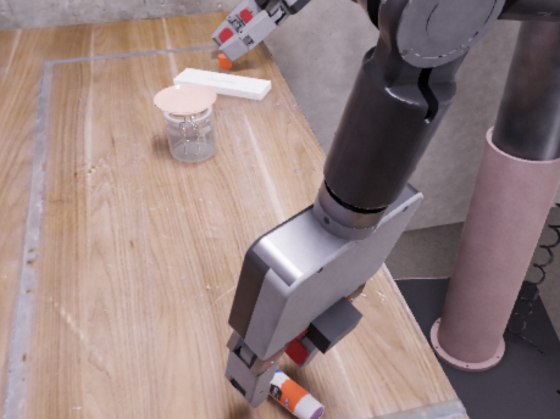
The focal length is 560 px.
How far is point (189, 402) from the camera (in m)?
0.60
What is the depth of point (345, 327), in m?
0.45
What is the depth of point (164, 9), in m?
1.44
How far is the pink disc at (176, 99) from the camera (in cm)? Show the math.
Actual span ~ 9.9 cm
Edge pixels: (153, 99), (215, 99)
Span in the image = 215 - 153 = 62 px
Distance = focal length * actual span / span in the image = 560 * 9.9 / 62 = 89.4 cm
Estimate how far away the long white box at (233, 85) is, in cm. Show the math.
Actual span ~ 19.7 cm
Edge pixels: (175, 76), (269, 91)
Span in the image = sqrt((269 - 175)**2 + (91 - 76)**2) = 95 px
Distance = focal length * actual span / span in the image = 560 * 19.7 / 95 = 116.1 cm
